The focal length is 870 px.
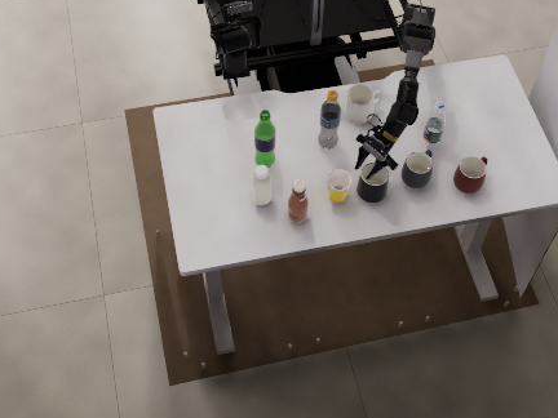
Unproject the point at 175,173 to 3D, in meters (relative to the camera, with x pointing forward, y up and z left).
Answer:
(2.609, 0.107, 0.311)

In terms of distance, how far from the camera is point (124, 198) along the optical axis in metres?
3.389

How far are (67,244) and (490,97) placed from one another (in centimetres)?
163.2

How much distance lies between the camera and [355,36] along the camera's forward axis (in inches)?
116.88

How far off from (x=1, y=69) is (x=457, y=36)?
2.008 metres

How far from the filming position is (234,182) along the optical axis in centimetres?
259.5

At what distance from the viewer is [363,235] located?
2.504 metres

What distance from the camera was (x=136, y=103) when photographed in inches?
143.10

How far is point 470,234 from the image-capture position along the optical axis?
3.168 m

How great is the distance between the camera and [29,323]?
10.204 ft

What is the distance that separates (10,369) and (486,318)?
167.1 cm

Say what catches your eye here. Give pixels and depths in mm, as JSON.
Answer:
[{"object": "white cup", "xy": [364, 106], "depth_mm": 2651}, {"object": "gray cup", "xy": [417, 164], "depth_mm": 2603}, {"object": "cola bottle", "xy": [327, 116], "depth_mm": 2515}, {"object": "red cup", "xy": [465, 177], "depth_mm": 2517}, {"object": "green soda bottle", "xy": [269, 158], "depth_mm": 2572}]

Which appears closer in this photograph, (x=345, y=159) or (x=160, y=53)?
(x=345, y=159)

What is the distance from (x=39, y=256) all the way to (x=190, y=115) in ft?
3.044

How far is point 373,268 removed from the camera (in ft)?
10.618

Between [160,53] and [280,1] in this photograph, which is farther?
[160,53]

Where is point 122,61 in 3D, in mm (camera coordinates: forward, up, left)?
(3758, 642, 681)
